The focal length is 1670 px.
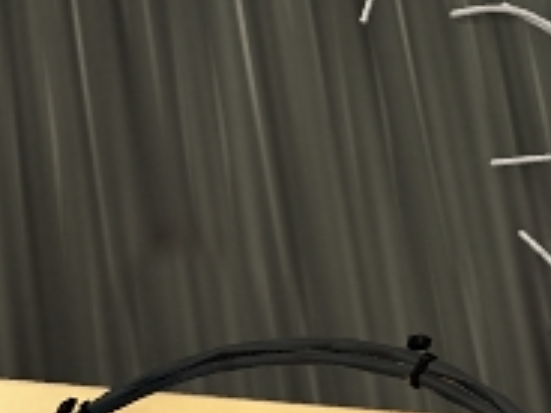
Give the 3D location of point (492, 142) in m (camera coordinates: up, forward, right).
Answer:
(0.075, 1.964, 0.254)

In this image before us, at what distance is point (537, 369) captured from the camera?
187.4 centimetres

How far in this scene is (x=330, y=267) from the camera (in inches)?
74.08

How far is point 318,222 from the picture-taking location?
6.229ft

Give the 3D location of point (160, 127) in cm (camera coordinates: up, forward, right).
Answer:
(9.0, 191.2, -13.2)

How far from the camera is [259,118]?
76.10 inches

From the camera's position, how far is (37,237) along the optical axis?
1845mm

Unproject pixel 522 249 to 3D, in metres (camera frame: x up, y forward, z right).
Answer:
(-0.050, 1.922, 0.284)

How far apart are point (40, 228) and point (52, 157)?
0.087 meters

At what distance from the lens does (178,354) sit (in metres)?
1.822

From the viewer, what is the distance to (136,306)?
183.4 centimetres

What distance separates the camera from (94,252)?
184.9 centimetres

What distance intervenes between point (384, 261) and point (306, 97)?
216 millimetres

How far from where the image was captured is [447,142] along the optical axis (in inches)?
77.01
